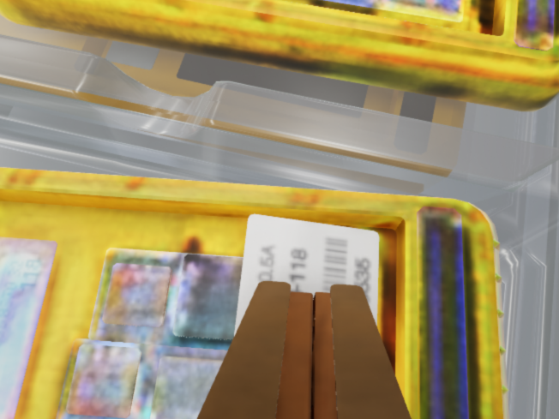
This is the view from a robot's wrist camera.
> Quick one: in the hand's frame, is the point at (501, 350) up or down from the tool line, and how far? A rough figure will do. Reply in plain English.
Measured in the wrist cam image, the point at (501, 350)'s vertical distance from the end effector's aim line is 1 centimeter down.
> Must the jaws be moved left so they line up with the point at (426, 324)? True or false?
false
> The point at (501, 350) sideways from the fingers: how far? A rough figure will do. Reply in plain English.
The left/right gap between the gripper fingers and the point at (501, 350) measures 3 centimeters right.
